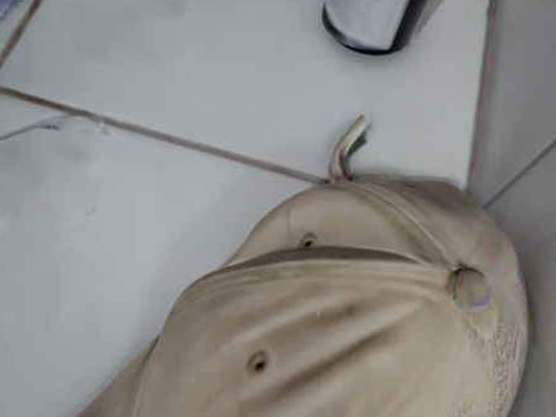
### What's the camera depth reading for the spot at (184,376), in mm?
171 millimetres

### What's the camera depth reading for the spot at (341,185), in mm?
198 millimetres

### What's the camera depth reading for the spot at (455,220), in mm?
182 millimetres

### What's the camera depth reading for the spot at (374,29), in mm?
322 millimetres

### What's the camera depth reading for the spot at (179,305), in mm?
199 millimetres

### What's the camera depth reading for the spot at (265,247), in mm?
209 millimetres

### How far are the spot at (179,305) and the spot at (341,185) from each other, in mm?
77 millimetres

